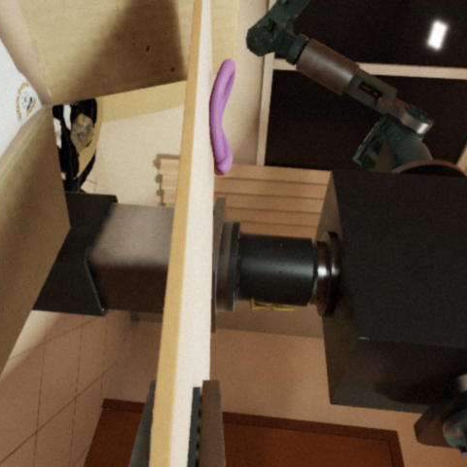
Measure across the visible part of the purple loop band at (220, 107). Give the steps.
True size ≈ 5.5 cm
Edge pixels: (218, 175), (223, 60)
Size in the image = √((223 − 218)² + (175 − 60)²) = 115 px
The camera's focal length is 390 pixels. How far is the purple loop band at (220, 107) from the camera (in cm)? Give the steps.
Distance = focal length × true size / size in the image = 390 × 5.5 / 115 = 18.7 cm
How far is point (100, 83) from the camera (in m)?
0.241
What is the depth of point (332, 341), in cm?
53.4
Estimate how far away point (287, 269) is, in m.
0.531
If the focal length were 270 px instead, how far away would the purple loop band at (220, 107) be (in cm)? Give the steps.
Distance = focal length × true size / size in the image = 270 × 5.5 / 115 = 12.9 cm
